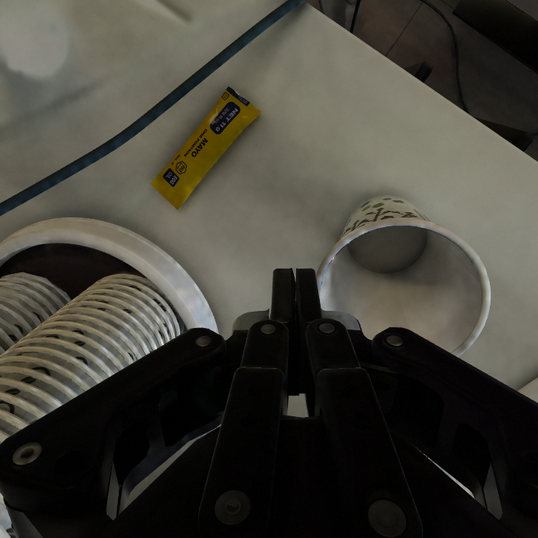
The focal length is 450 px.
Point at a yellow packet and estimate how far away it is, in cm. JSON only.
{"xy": [224, 131], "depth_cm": 32.4}
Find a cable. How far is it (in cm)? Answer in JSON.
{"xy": [214, 65], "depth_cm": 26.4}
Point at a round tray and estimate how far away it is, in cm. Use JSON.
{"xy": [76, 254], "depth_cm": 35.7}
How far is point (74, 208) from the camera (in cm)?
37.2
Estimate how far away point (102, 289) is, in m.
0.33
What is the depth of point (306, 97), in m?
0.32
